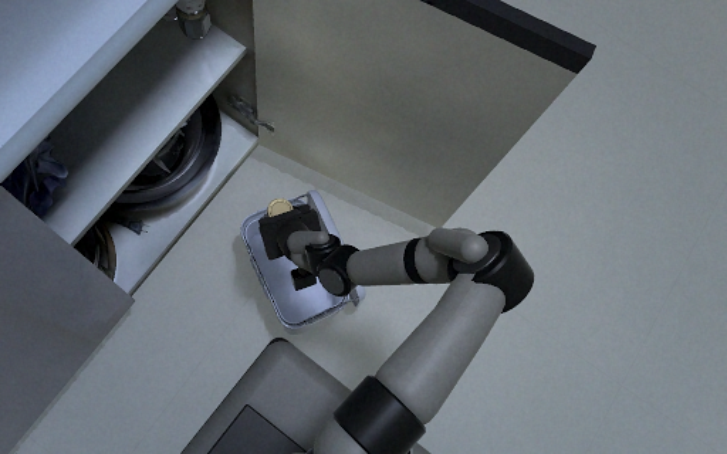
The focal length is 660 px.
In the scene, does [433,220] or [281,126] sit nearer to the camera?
[281,126]

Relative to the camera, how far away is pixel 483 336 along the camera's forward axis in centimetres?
74.6

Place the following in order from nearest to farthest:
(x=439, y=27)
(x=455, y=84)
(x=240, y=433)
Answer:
1. (x=439, y=27)
2. (x=455, y=84)
3. (x=240, y=433)

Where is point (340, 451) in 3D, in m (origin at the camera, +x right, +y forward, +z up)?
(-0.024, 0.681, -0.230)

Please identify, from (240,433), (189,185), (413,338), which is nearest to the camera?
(413,338)

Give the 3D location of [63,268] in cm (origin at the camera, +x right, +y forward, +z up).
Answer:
(-41.9, 92.9, -5.8)

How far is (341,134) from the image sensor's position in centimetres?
122.7

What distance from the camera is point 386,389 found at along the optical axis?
2.295 feet

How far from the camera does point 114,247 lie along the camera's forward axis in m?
1.294

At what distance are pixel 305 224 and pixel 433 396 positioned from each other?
0.504 m

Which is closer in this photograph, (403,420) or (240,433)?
(403,420)

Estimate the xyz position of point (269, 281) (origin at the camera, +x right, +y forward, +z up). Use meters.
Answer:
(-0.208, 1.467, -0.121)

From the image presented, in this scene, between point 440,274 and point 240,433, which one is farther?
point 240,433

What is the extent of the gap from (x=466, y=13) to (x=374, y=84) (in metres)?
0.259

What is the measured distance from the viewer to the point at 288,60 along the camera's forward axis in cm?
106.3

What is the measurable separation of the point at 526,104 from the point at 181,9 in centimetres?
54.4

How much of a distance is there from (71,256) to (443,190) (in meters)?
0.661

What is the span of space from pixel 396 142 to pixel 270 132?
0.316m

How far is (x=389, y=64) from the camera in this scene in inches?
37.47

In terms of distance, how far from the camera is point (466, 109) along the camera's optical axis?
974mm

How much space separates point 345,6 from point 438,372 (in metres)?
0.485

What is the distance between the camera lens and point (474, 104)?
95.2cm

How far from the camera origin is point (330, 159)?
4.455ft
